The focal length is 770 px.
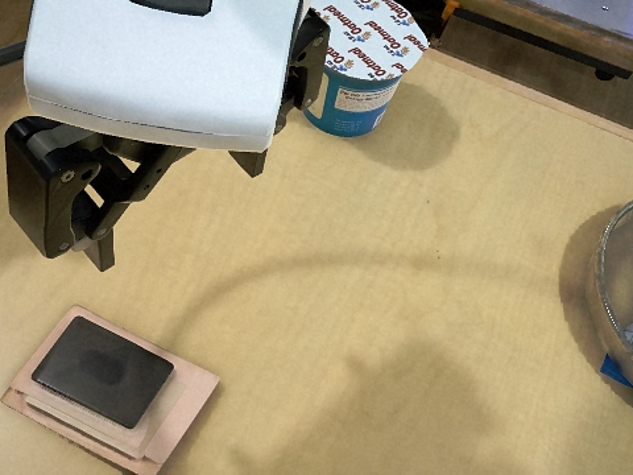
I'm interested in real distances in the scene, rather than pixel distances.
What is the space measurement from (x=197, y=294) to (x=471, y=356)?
20.0 cm

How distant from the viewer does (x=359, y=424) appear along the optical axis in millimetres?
507

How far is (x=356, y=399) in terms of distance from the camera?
516mm

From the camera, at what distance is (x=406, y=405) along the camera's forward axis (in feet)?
1.704

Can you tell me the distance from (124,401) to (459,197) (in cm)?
31.0

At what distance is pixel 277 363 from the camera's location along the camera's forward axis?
0.521 m

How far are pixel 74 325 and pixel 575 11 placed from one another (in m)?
0.550

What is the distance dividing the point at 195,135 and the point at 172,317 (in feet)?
1.147

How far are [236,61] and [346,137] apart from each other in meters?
0.453

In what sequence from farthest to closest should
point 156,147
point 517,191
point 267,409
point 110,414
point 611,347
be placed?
point 517,191 > point 611,347 > point 267,409 > point 110,414 > point 156,147

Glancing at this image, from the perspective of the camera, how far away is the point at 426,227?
60.3 centimetres

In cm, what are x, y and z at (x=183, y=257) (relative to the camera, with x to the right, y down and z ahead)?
(-9.6, 1.5, 55.5)

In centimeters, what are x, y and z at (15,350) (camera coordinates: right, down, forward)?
(-19.5, 7.3, 49.8)

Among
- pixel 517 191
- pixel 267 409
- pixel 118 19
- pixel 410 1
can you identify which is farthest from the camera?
pixel 410 1

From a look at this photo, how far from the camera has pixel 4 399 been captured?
1.569 ft

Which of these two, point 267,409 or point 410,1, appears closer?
point 267,409

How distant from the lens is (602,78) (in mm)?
1893

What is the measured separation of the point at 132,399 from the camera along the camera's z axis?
18.74 inches

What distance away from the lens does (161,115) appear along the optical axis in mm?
189

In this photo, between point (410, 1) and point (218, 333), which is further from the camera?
point (410, 1)

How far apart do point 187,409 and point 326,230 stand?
178mm

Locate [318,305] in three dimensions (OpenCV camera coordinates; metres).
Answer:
(0.001, 0.049, 0.551)
